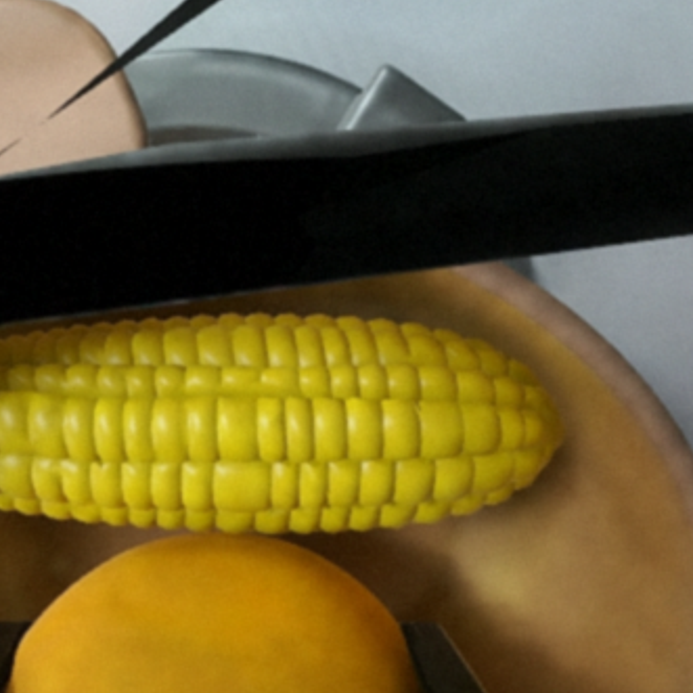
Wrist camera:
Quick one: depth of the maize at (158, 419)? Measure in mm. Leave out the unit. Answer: 91
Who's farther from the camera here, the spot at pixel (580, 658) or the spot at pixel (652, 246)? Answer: spot at pixel (652, 246)
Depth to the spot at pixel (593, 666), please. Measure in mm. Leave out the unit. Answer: 113
